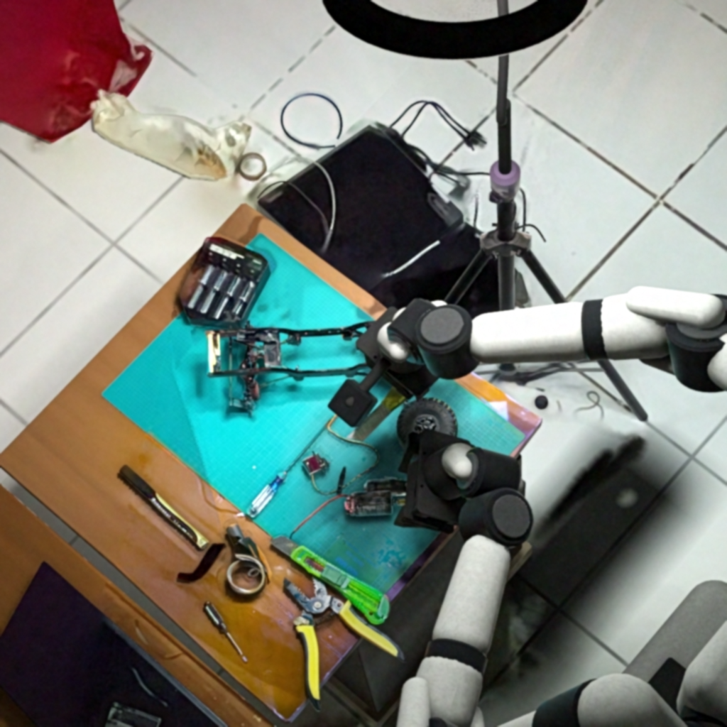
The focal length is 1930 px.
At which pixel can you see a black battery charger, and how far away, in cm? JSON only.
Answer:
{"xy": [232, 267], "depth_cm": 248.2}

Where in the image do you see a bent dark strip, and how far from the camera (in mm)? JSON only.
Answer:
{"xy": [214, 549], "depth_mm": 2351}

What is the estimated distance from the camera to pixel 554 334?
200.9 cm

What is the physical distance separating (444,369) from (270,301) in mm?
486

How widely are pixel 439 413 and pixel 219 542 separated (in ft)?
1.02

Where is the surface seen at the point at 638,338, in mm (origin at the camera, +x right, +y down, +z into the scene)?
(282, -26, 1984)

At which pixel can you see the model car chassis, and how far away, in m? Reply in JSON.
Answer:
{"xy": [268, 336], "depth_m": 2.397}

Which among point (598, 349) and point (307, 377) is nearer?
point (598, 349)

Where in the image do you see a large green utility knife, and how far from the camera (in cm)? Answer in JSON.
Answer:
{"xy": [357, 587], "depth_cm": 231.8}

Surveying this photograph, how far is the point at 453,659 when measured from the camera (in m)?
1.98

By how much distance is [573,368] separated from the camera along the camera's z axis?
2.74 m

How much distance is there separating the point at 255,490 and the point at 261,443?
6.3 cm

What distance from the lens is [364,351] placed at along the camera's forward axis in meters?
2.23

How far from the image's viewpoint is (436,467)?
2.17 metres

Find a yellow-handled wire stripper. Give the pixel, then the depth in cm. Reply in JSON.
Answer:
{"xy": [310, 645], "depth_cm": 229.3}

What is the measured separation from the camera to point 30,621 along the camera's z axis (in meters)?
2.33

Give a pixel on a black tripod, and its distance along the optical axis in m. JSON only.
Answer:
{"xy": [510, 172], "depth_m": 2.302}

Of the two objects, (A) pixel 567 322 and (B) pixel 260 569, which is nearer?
(A) pixel 567 322

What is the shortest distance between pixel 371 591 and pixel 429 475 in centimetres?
20.6

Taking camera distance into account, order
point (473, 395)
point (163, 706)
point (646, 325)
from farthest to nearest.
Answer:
point (473, 395), point (163, 706), point (646, 325)

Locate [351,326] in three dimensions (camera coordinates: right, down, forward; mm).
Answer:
(-15, -46, 2401)

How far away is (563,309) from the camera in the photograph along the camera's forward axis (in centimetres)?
201.8

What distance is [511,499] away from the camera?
2059 mm
